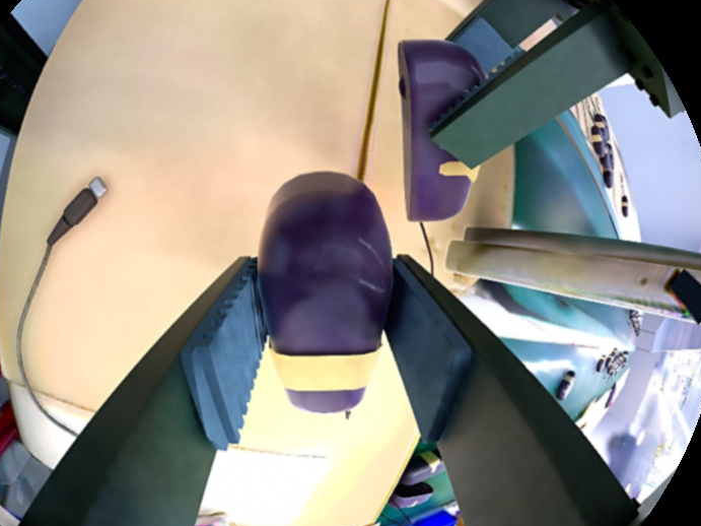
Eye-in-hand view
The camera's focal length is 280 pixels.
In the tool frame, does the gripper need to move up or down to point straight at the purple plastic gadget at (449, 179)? up
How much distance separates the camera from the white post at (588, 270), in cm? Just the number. 12.0
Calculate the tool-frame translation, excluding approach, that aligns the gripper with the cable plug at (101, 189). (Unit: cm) left: 13.8, then up: 3.8
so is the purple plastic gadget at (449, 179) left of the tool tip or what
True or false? false
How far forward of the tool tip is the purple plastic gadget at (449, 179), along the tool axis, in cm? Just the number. 4.2
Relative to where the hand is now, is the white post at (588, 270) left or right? right
